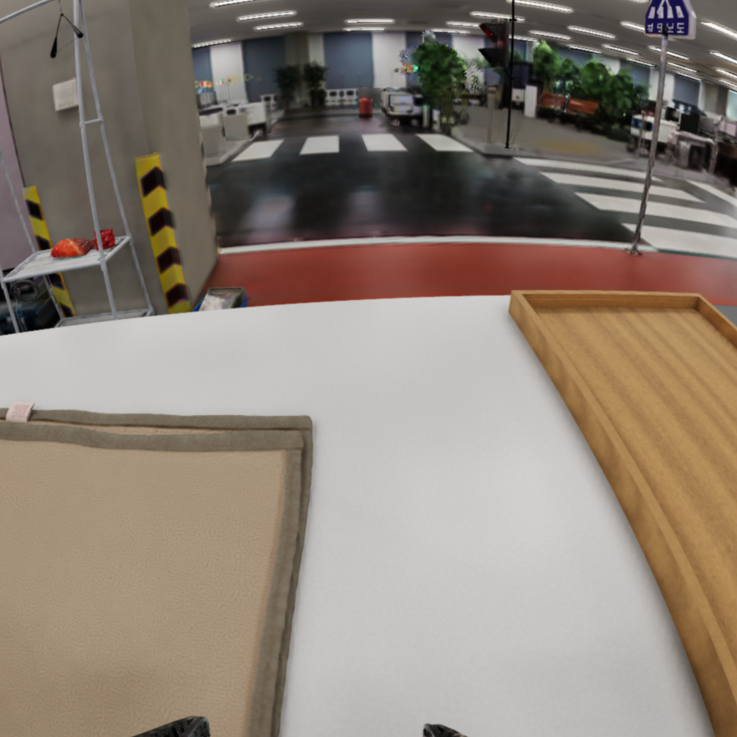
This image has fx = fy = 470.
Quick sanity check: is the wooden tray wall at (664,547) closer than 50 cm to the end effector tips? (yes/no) yes
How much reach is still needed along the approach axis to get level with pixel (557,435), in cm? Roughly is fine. 21 cm
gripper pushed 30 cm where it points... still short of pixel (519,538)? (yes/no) no
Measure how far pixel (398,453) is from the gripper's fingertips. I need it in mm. 211 mm
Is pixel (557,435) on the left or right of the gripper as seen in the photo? right
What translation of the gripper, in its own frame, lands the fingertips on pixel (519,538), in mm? 108 mm to the right, 14 mm down and 140 mm forward
